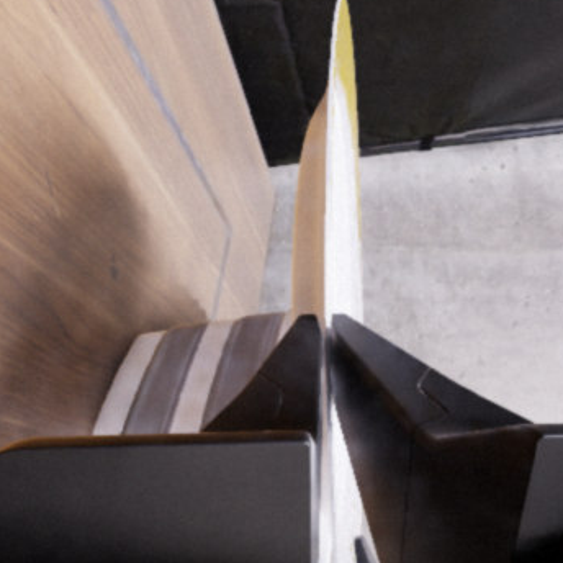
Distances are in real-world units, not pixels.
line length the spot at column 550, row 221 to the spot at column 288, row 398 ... 1011 mm
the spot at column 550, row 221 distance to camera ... 926 mm
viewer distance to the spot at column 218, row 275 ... 722 mm
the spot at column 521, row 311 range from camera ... 858 mm
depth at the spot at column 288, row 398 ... 68 mm
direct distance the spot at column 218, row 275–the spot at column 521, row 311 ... 546 mm
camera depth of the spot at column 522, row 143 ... 1019 mm
